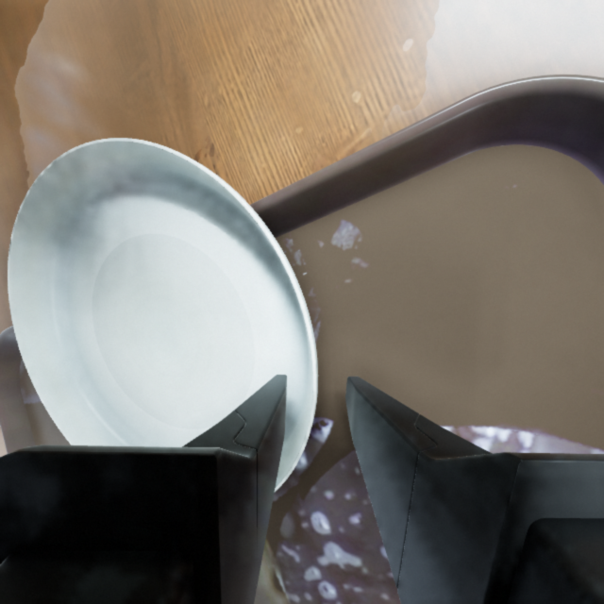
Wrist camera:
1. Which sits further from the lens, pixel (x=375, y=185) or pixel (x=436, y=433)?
Pixel (x=375, y=185)
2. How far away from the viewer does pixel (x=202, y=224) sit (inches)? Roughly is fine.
5 inches
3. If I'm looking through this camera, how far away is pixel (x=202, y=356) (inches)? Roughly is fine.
6 inches
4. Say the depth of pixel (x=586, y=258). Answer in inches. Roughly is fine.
4 inches
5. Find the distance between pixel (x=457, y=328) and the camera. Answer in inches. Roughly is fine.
4 inches
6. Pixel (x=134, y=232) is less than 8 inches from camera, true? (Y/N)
Y
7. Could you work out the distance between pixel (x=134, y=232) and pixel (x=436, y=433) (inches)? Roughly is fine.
6 inches
